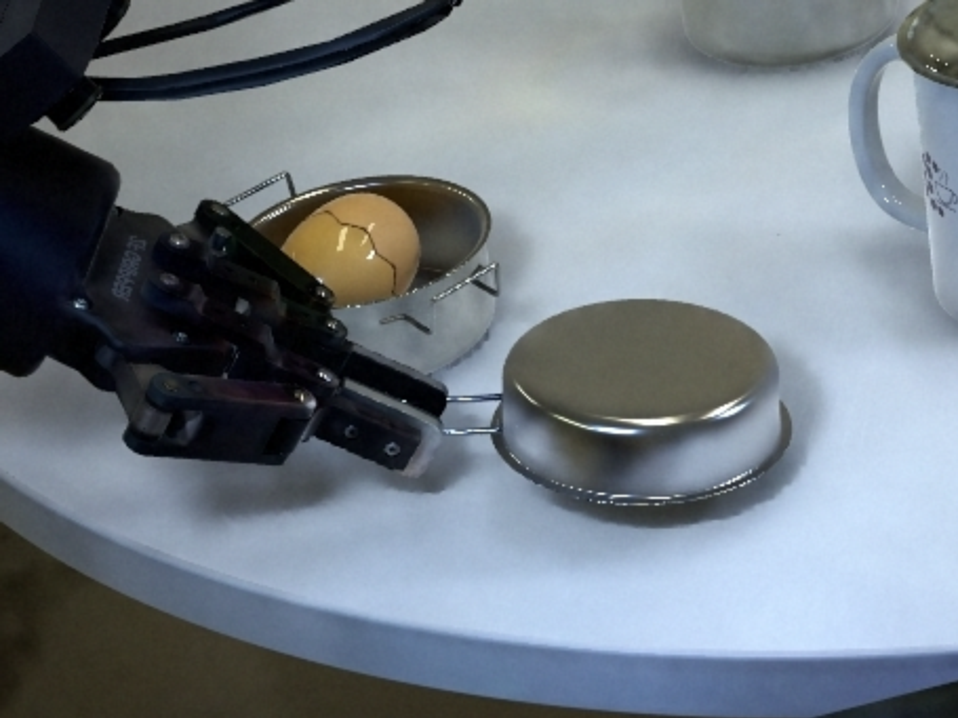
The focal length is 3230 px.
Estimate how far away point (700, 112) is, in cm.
129.3
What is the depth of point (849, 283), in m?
1.161
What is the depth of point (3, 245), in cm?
99.2
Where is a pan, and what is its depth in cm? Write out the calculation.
Pixel: (660, 420)
Opposite edges: (446, 402), (781, 402)
Span in pixels = 781 − 446 = 335 px
True span ≈ 11.4 cm
Distance = focal length × true span ÷ span in pixels = 3230 × 11.4 ÷ 335 = 109.9 cm
